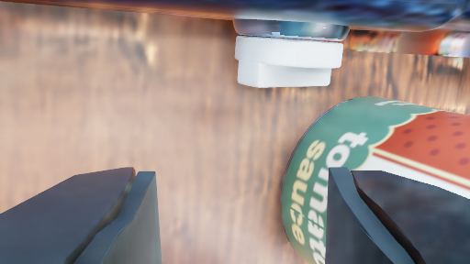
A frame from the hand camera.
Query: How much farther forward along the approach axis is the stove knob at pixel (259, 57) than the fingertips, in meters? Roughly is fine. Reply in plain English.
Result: The approach depth from the fingertips to the stove knob at pixel (259, 57) is about 0.05 meters.
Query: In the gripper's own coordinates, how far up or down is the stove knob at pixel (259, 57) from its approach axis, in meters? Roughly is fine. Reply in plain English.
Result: The TCP, moving up or down in gripper coordinates to center on the stove knob at pixel (259, 57), needs to go 0.02 meters up.
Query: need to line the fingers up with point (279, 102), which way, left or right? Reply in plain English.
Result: The side of the gripper that point (279, 102) is on is the right.
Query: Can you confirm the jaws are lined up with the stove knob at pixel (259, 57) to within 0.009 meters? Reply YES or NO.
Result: NO
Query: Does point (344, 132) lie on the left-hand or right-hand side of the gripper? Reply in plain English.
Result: In this image, point (344, 132) sits on the gripper's right.
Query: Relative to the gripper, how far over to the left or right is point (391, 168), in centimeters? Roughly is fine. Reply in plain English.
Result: Seen from the wrist camera, point (391, 168) is offset from the fingertips by 4 centimeters to the right.
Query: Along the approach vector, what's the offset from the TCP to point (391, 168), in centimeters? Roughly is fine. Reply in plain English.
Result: Projected onto the approach axis, the distance from the fingertips to point (391, 168) comes to 4 centimeters.
